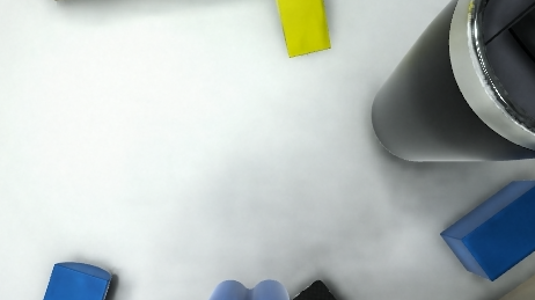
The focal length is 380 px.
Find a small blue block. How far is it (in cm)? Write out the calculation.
Pixel: (78, 283)
Edges: (48, 282), (104, 299)
Span in pixels = √((104 - 48)² + (299 - 282)²) = 59 px
Actual span ≈ 3.7 cm
Distance = focal length × actual span / span in pixels = 380 × 3.7 / 59 = 23.8 cm
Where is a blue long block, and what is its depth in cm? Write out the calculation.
Pixel: (514, 233)
Edges: (487, 199), (528, 255)
Span in pixels = √((528 - 487)² + (255 - 199)²) = 69 px
Actual span ≈ 4.1 cm
Distance = focal length × actual span / span in pixels = 380 × 4.1 / 69 = 22.6 cm
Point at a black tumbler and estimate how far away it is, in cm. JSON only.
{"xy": [412, 104], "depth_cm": 16.5}
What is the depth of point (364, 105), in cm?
25.7
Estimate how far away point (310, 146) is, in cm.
25.6
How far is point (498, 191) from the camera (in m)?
0.25
